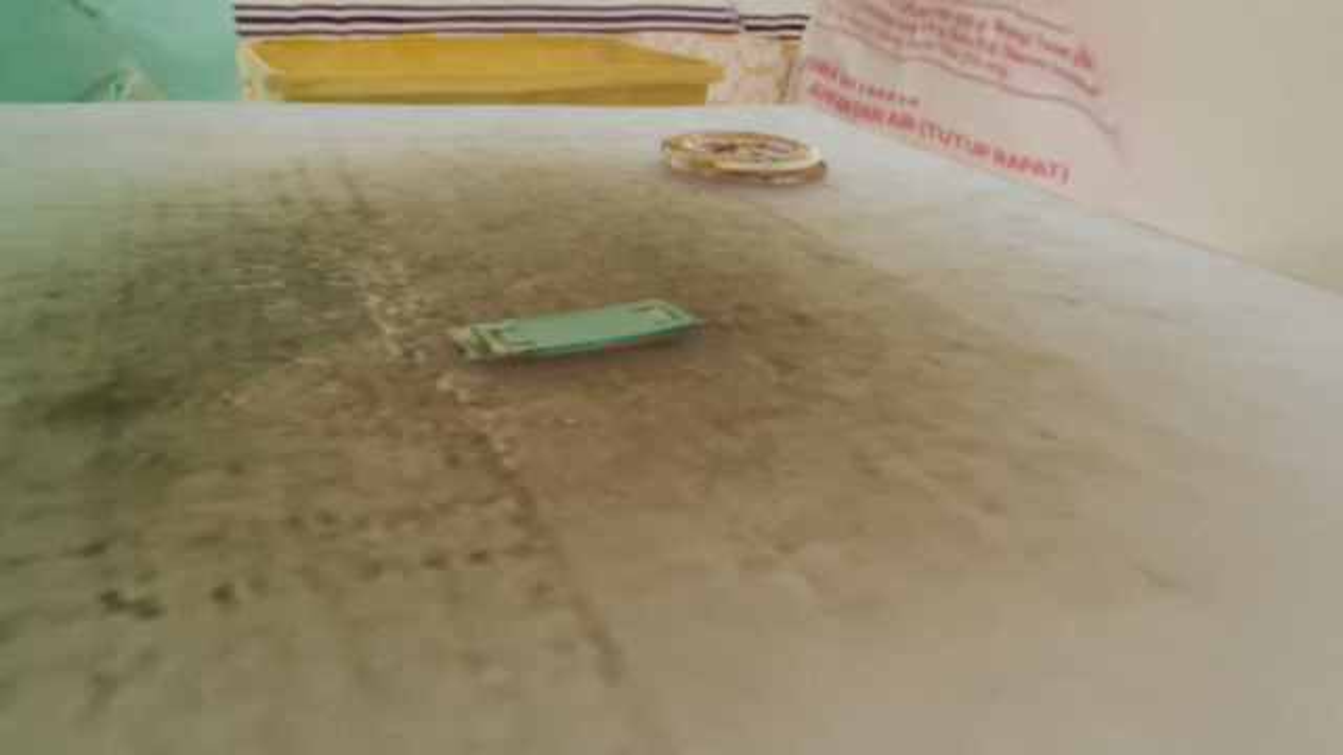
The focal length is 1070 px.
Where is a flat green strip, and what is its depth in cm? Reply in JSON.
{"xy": [651, 321], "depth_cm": 14.4}
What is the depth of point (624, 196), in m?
0.22
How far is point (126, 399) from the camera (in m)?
0.12
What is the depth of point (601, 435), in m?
0.12
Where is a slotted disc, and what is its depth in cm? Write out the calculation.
Position in the image: (785, 147)
Edge pixels: (661, 149), (816, 149)
Span in pixels = 816 - 661 = 155 px
Real span ≈ 3.7 cm
Depth = focal length * real span / span in pixels = 1070 * 3.7 / 155 = 25.5 cm
